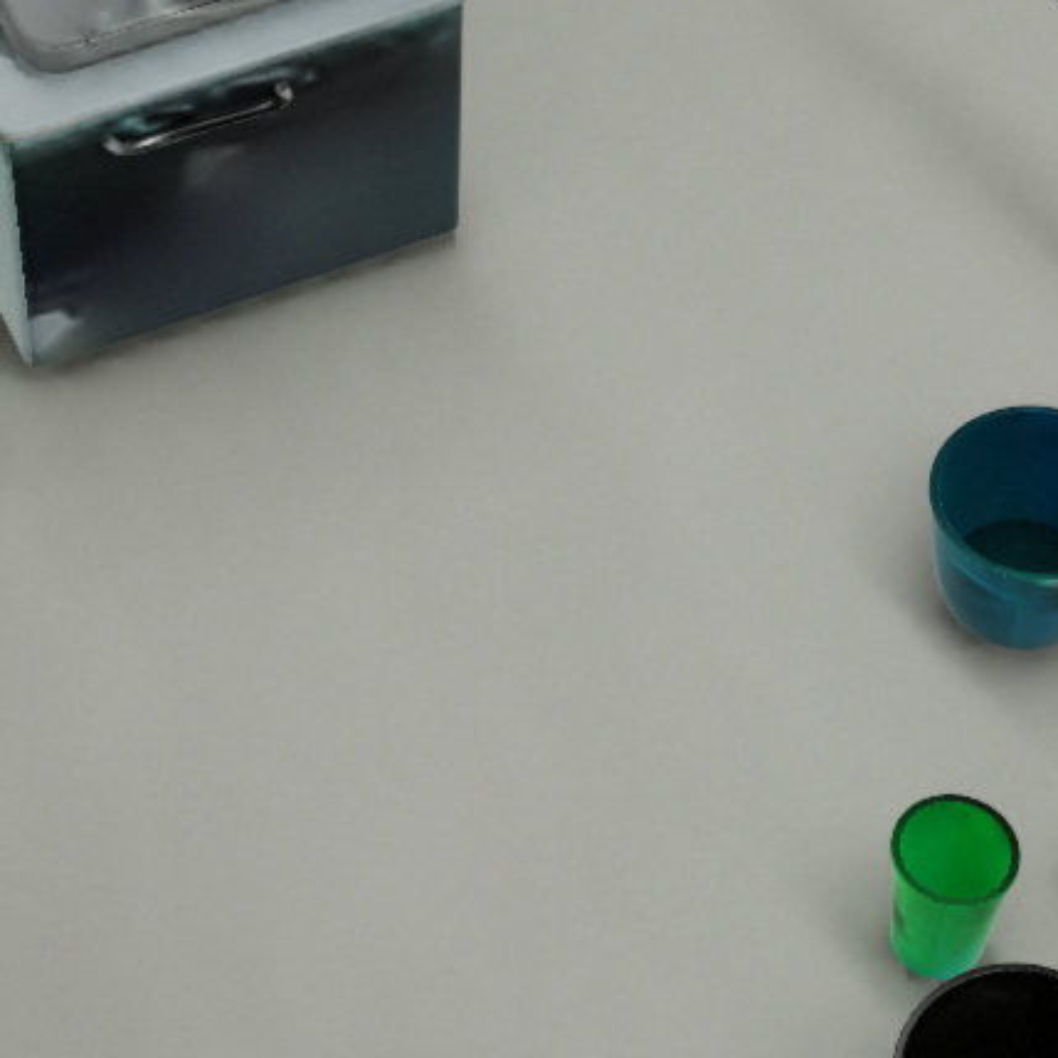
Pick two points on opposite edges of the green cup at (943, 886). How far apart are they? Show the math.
Physical span ≈ 5.7 cm
Edge pixels: (892, 886), (1010, 886)
Apparent span = 1010 - 892 = 118 px
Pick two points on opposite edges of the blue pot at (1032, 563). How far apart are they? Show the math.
Physical span ≈ 12.1 cm
Edge pixels: (1038, 405), (1038, 647)
Apparent span = 647 - 405 = 242 px
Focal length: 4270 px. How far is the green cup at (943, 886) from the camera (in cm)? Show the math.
Depth = focal length × physical span / apparent span = 4270 × 5.7 / 118 = 206.3 cm
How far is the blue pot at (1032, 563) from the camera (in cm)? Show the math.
Depth = focal length × physical span / apparent span = 4270 × 12.1 / 242 = 213.5 cm
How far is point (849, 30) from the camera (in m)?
2.40
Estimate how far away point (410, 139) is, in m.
2.19
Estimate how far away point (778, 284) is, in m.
2.28
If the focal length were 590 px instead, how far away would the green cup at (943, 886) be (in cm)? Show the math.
Depth = focal length × physical span / apparent span = 590 × 5.7 / 118 = 28.5 cm
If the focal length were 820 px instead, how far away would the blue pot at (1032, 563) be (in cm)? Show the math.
Depth = focal length × physical span / apparent span = 820 × 12.1 / 242 = 41.0 cm
